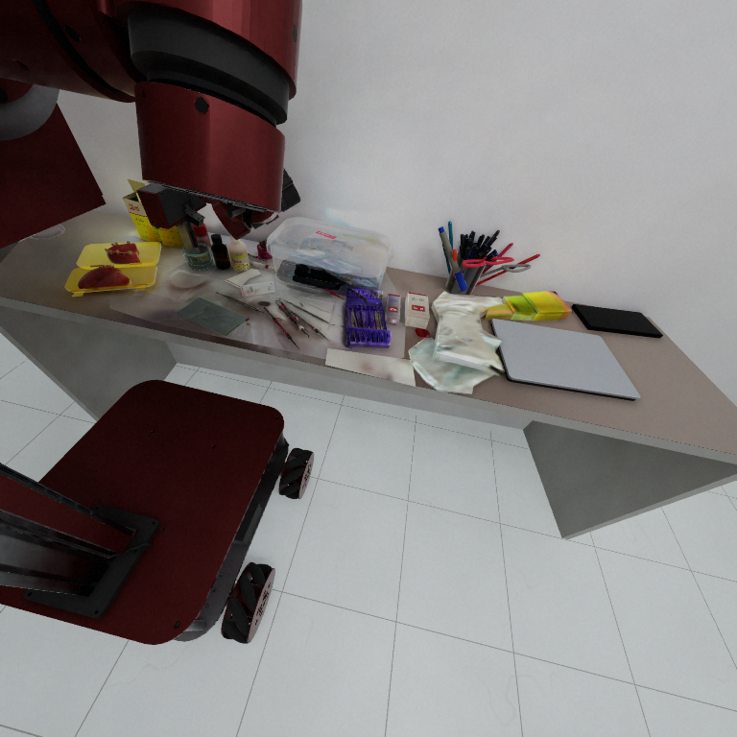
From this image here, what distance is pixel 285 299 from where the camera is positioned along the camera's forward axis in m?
0.756

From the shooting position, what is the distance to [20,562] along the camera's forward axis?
46.6 cm

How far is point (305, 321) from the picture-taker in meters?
0.698

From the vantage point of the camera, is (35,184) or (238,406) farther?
(238,406)

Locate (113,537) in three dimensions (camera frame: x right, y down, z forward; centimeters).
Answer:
(-53.2, 35.3, 60.6)

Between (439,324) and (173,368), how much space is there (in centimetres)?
137.1

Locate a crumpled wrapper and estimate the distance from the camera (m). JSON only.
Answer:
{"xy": [468, 335], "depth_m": 0.691}

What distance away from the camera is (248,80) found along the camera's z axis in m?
0.156

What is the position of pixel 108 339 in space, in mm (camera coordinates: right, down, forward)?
(-951, -107, 1064)

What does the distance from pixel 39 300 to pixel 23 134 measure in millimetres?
592

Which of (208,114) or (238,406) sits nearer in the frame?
(208,114)

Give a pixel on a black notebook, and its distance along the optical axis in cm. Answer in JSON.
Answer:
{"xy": [592, 314], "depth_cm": 87.2}

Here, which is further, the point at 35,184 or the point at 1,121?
the point at 35,184

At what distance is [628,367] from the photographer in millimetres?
749

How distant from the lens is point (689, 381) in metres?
0.742

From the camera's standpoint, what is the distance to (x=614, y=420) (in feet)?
2.042

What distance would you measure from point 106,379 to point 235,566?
2.732 ft

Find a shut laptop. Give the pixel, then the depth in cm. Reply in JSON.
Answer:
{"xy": [565, 352], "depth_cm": 73.0}

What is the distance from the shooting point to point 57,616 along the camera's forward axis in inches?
23.63

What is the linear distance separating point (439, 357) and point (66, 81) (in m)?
0.607
